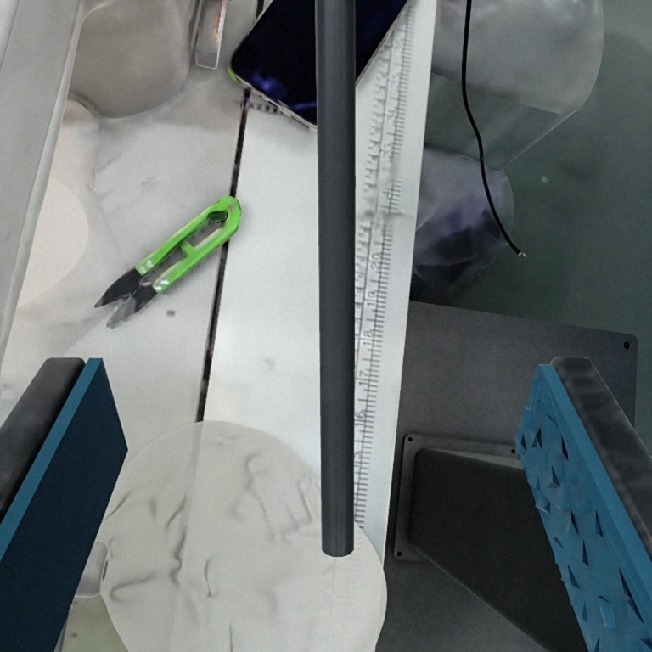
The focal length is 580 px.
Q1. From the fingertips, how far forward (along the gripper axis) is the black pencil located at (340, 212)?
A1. Something like 2.9 centimetres.

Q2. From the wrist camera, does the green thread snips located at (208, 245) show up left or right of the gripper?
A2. Going by the photo, left.

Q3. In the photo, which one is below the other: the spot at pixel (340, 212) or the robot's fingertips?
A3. In the photo, the robot's fingertips are below the spot at pixel (340, 212).

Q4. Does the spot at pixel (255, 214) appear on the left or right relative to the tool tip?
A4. left

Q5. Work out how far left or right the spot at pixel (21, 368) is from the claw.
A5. 17.2 centimetres left, approximately.

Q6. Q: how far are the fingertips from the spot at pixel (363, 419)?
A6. 27.6 centimetres.

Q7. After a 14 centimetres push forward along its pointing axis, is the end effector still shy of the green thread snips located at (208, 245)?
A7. Yes.

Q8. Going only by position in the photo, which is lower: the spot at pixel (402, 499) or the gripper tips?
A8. In the photo, the spot at pixel (402, 499) appears lower than the gripper tips.

